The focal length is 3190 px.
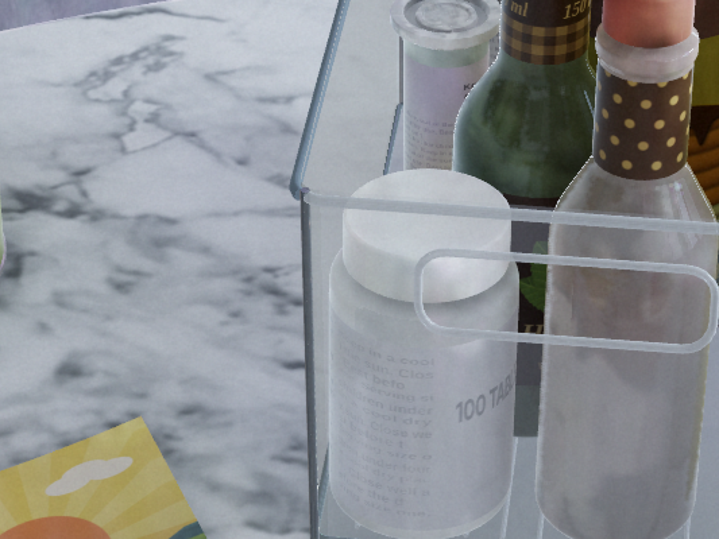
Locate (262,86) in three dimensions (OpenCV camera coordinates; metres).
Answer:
(-0.035, -0.065, 1.138)

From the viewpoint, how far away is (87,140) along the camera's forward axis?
43.64 inches

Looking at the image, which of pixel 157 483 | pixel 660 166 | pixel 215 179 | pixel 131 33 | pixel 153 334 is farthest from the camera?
pixel 131 33

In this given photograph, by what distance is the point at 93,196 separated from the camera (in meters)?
1.08

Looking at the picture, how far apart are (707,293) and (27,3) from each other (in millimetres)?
761

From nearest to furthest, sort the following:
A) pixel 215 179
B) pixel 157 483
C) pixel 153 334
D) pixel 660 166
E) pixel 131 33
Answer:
pixel 660 166, pixel 157 483, pixel 153 334, pixel 215 179, pixel 131 33

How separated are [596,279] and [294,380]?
158 mm

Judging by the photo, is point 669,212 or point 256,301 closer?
point 669,212

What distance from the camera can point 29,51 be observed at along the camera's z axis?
1.16 metres

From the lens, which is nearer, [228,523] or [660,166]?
[660,166]

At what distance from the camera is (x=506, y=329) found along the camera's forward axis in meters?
0.89

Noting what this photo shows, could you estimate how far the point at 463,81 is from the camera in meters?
1.00

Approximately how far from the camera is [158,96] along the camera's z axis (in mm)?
1133

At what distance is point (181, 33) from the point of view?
1.17m

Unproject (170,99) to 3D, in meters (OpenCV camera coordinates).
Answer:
(-0.067, -0.060, 1.131)

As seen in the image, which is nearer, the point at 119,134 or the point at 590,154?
the point at 590,154

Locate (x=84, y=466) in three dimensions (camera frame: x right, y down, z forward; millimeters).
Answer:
(-80, 58, 933)

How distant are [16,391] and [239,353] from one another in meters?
0.07

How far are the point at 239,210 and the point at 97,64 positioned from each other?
0.11 meters

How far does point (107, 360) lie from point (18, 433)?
45 millimetres

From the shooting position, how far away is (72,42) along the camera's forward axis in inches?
45.80

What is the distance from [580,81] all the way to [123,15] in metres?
0.32

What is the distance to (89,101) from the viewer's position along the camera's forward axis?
1.13m
